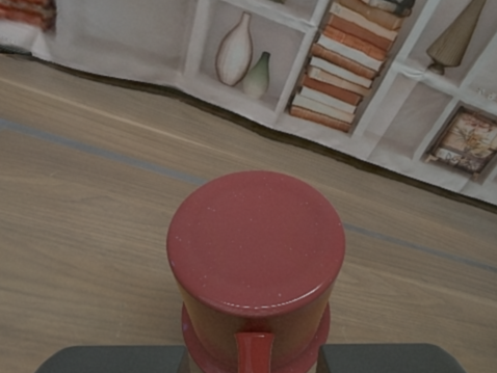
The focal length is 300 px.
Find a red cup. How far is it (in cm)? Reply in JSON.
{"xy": [257, 326], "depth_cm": 11.6}
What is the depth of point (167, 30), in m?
0.522
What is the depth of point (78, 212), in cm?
30.3
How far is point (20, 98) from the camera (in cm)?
42.1
